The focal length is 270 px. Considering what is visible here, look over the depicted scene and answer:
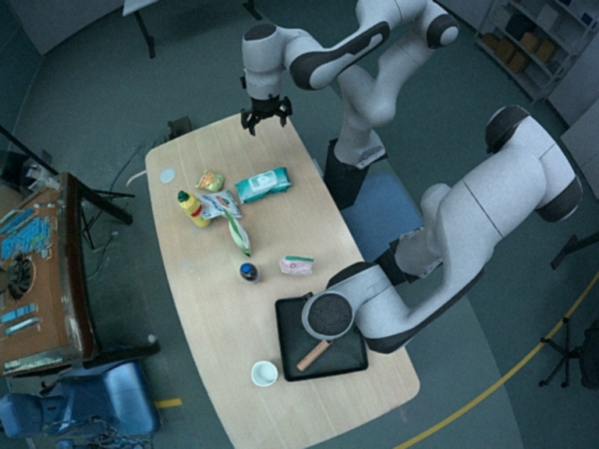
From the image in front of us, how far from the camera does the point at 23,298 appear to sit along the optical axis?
82.9cm

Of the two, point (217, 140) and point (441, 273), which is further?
point (441, 273)

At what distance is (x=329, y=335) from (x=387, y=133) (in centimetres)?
198.8

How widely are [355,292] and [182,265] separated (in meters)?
0.740

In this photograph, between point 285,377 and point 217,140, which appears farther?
point 217,140

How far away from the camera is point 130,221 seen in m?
1.753

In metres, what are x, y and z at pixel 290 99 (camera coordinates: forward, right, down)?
(2.166, -0.077, -1.074)

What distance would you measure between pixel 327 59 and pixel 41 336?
1.529 m

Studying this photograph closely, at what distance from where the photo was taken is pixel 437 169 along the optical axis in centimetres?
192.6

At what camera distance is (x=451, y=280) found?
1.157 feet

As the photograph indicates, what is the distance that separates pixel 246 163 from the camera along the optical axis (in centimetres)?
109.5

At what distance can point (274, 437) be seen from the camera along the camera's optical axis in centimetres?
73.1

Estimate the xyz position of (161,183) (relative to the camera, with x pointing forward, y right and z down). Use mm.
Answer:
(1068, -597, -178)

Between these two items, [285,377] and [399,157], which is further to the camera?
[399,157]

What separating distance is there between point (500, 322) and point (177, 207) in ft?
7.052

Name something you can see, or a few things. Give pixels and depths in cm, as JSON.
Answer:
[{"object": "wooden rolling pin", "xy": [310, 358], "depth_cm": 80.6}, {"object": "teal wet wipes pack", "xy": [261, 183], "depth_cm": 99.9}, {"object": "green snack bag", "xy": [214, 185], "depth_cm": 101.0}, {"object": "yellow bottle", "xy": [193, 204], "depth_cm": 82.4}]

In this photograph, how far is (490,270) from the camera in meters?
1.639

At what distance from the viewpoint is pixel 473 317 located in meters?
1.528
